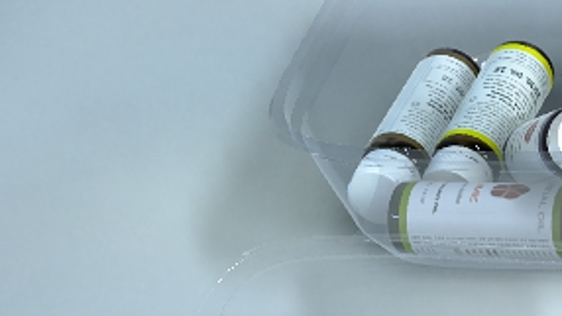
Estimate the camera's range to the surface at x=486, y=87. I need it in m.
About 1.15 meters.
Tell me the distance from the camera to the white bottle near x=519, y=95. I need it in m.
About 1.15 meters.
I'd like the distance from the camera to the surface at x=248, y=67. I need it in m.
About 1.26 meters.
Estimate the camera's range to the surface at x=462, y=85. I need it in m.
About 1.17 meters.
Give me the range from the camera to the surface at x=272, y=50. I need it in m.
About 1.26 meters.
